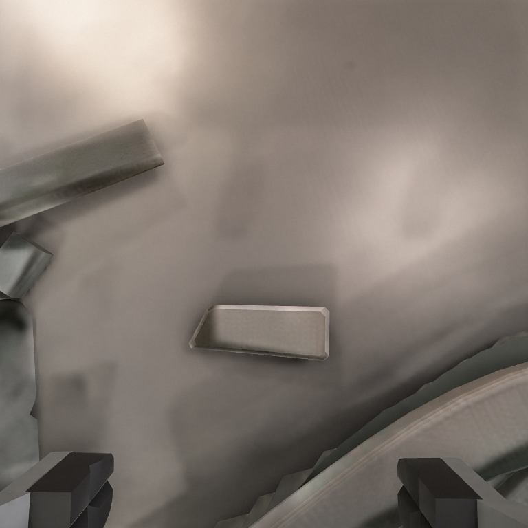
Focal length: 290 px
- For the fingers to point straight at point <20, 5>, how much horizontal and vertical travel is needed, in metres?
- 0.130 metres left; 0.202 metres up
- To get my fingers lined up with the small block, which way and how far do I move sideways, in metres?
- 0.007 metres left
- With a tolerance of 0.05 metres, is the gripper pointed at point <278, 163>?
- Nope
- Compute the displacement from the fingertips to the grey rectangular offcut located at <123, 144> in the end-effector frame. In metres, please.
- 0.063 metres left; 0.116 metres up; 0.050 metres forward
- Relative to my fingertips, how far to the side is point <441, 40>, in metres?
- 0.100 metres right
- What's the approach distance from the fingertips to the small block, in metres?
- 0.044 metres
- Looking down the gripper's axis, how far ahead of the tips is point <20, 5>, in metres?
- 0.068 metres
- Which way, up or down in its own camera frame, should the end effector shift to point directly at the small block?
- Up
